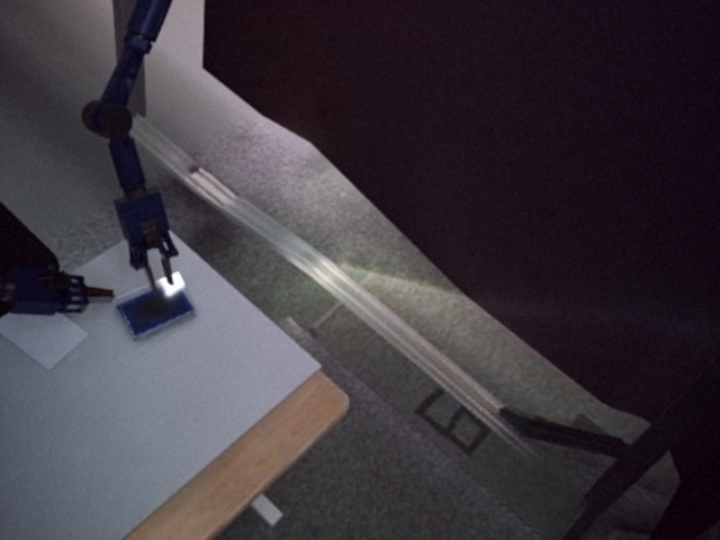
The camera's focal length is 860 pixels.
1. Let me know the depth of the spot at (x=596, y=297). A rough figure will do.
2.3 m
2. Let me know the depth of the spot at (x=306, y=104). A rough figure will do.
2.8 m
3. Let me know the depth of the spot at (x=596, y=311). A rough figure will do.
2.3 m
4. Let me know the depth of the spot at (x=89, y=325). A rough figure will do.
1.7 m
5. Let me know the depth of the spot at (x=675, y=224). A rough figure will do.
2.0 m
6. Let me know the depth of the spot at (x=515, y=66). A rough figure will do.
2.0 m
